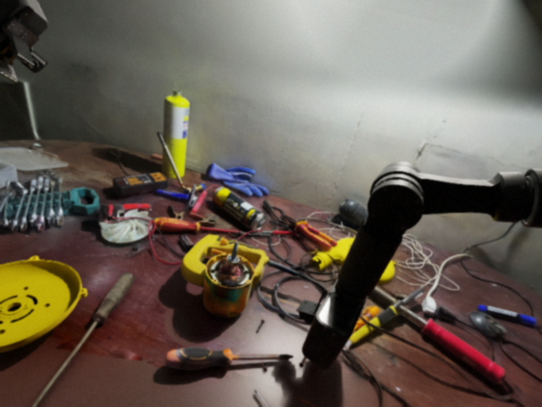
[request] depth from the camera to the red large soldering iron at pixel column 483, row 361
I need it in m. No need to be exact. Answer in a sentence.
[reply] The z-distance from the camera to the red large soldering iron at pixel column 483, row 361 is 0.48 m.
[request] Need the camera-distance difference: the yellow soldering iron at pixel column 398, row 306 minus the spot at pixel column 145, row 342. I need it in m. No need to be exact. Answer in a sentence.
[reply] In this image, the yellow soldering iron at pixel column 398, row 306 is behind the spot at pixel column 145, row 342 by roughly 0.13 m.
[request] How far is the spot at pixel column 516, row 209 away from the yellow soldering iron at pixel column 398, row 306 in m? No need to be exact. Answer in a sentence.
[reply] The estimated distance from the yellow soldering iron at pixel column 398, row 306 to the spot at pixel column 516, row 209 is 0.34 m.
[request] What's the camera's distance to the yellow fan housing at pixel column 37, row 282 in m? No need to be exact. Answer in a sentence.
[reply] The distance between the lens and the yellow fan housing at pixel column 37, row 282 is 0.44 m.
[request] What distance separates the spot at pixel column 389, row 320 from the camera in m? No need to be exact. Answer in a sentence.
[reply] Along the camera's viewing axis, the spot at pixel column 389, row 320 is 0.56 m out.
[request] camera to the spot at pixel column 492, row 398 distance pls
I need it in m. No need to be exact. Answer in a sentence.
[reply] The spot at pixel column 492, row 398 sits 0.46 m from the camera.
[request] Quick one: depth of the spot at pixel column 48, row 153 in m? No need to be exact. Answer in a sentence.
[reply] The distance from the camera to the spot at pixel column 48, row 153 is 0.82 m.
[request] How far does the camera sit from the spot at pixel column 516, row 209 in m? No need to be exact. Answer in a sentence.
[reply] The z-distance from the camera to the spot at pixel column 516, row 209 is 0.27 m.
